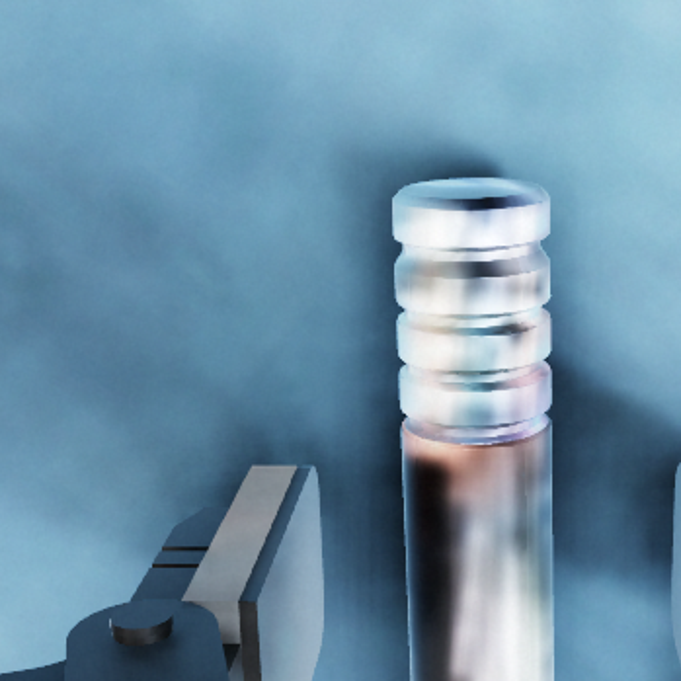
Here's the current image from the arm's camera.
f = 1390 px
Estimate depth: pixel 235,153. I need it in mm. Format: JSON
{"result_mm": 155}
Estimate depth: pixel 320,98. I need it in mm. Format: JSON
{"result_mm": 152}
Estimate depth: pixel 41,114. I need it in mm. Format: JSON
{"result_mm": 156}
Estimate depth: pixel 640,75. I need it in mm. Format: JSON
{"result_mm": 148}
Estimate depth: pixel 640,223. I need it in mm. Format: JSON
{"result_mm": 152}
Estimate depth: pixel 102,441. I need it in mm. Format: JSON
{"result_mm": 165}
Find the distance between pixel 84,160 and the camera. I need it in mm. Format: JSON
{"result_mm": 157}
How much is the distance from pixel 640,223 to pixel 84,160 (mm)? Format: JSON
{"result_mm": 61}
